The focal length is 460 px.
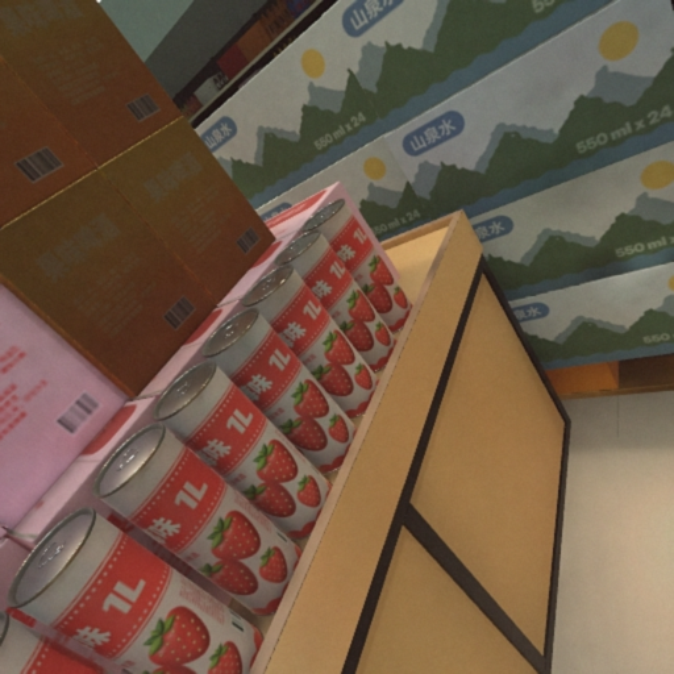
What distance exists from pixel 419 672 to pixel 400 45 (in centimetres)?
97.6

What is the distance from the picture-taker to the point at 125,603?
14.04 inches

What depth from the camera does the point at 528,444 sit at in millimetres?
991

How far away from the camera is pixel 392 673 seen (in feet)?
1.799

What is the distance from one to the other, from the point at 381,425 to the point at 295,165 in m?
0.736

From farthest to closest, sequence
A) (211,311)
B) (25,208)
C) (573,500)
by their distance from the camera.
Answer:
(573,500), (211,311), (25,208)

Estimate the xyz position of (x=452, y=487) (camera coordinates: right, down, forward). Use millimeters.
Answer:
(182, 238, 727)

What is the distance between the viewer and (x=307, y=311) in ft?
1.882

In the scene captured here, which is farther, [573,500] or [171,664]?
[573,500]

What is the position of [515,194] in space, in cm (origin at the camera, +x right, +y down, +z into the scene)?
(35.7, -28.6, 92.3)

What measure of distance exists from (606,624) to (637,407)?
522 millimetres

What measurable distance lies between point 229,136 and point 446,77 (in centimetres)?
53.7

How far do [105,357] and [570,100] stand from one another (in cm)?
82.2

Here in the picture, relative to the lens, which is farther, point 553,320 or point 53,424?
point 553,320

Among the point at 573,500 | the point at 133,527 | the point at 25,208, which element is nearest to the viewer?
the point at 133,527

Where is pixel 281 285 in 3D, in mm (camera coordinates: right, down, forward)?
(-67, -62, 550)

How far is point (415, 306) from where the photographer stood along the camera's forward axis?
75.1cm

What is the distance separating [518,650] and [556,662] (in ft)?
0.470

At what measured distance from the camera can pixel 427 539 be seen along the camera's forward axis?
64.1cm

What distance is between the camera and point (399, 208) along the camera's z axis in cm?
106.2

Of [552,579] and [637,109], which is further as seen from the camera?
[552,579]

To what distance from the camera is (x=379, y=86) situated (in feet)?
2.908

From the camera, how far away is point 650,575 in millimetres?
871
